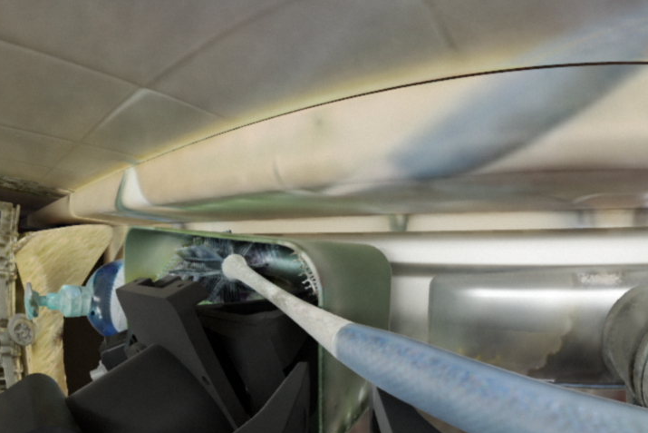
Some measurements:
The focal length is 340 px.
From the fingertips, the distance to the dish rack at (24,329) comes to 35.7 centimeters.
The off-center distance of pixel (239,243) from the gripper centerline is 6.9 centimeters to the left.
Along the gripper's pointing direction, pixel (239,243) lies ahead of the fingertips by 12.6 centimeters.
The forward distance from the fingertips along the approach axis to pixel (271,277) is 11.2 centimeters.
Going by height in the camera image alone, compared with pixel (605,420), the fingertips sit higher.
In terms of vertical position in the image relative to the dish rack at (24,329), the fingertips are further down.
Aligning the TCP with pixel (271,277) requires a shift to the left.
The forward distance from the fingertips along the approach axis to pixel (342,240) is 12.6 centimeters.
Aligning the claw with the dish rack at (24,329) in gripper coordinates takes 32.8 centimeters to the left and 10.2 centimeters down.
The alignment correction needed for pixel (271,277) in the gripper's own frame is 4.6 centimeters to the left and 2.7 centimeters down.
